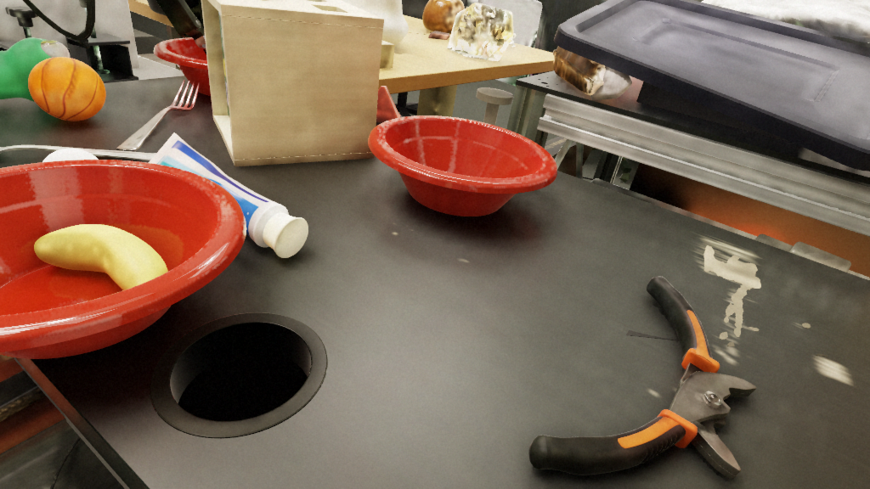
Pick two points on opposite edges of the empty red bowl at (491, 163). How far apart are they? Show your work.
True span: about 15.5 cm
Opposite edges: (369, 149), (549, 185)
Span in pixels = sqrt((549 - 369)^2 + (185 - 149)^2) = 184 px
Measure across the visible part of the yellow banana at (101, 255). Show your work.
True span: about 2.8 cm
Opposite edges: (96, 271), (112, 226)
Span in pixels = sqrt((112 - 96)^2 + (271 - 226)^2) = 48 px
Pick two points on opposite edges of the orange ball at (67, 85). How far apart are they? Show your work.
True span: about 6.1 cm
Opposite edges: (53, 116), (80, 61)
Span in pixels = sqrt((80 - 53)^2 + (116 - 61)^2) = 61 px
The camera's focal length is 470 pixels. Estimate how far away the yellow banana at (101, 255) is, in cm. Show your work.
Depth = focal length * true span / span in pixels = 470 * 2.8 / 48 = 27.4 cm
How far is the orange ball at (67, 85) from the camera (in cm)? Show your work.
Depth = focal length * true span / span in pixels = 470 * 6.1 / 61 = 47.0 cm
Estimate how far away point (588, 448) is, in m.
0.213
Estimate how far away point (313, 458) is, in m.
0.209
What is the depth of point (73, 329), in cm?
18.8
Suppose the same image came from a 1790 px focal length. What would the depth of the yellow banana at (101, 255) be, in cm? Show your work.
Depth = focal length * true span / span in pixels = 1790 * 2.8 / 48 = 104.4 cm
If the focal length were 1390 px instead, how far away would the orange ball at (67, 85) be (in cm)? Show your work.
Depth = focal length * true span / span in pixels = 1390 * 6.1 / 61 = 139.0 cm
